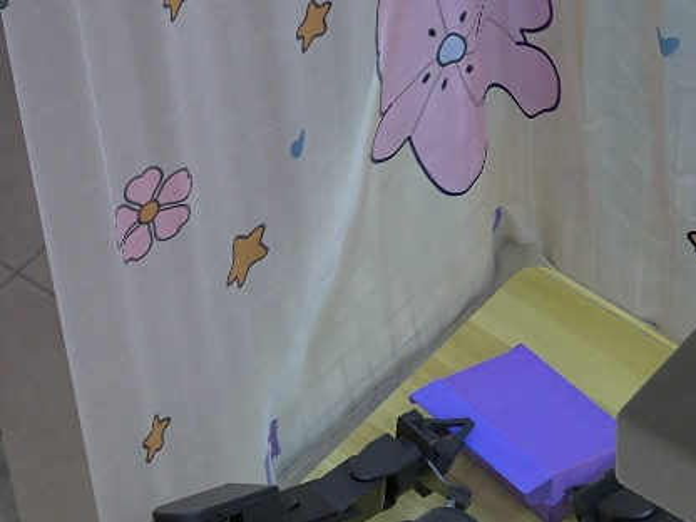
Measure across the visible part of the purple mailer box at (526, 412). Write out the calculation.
Actual size ≈ 16.4 cm
Edge pixels: (480, 467), (559, 374)
Apparent size = √((559 - 480)² + (467 - 374)²) = 122 px
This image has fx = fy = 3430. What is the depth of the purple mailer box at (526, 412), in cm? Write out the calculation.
Distance = focal length × actual size / apparent size = 3430 × 16.4 / 122 = 461.1 cm
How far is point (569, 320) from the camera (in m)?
4.608
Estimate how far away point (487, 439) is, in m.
4.347
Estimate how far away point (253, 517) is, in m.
4.058
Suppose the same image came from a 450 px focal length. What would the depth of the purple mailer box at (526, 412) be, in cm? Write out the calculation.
Distance = focal length × actual size / apparent size = 450 × 16.4 / 122 = 60.5 cm
